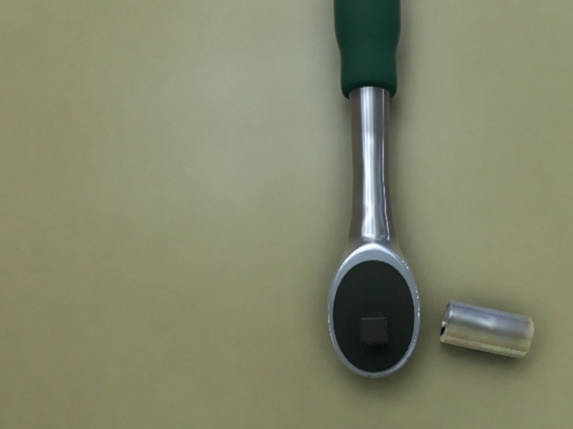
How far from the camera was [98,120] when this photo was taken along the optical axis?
16.3 cm

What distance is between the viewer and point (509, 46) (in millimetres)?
139

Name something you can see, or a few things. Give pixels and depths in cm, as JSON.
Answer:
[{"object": "short socket", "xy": [457, 314], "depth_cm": 10.5}, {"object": "green handled ratchet wrench", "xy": [376, 298], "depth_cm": 10.8}]

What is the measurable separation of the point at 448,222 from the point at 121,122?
0.397 feet

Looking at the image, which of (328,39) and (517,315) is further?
(328,39)

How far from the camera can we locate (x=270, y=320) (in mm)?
126

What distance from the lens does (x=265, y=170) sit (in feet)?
0.463

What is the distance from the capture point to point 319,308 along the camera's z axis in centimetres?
12.5

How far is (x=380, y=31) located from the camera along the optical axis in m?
0.130

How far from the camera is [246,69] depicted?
6.11 inches

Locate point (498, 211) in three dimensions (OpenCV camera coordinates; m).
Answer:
(0.063, -0.002, 0.123)

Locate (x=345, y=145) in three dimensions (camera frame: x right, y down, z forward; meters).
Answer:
(0.018, -0.022, 0.138)

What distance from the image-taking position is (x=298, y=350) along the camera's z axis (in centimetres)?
12.2

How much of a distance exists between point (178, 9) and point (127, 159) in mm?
69

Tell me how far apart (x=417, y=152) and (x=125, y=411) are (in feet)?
0.404

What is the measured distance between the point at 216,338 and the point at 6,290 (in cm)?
9.3

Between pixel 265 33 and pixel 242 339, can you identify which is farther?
pixel 265 33
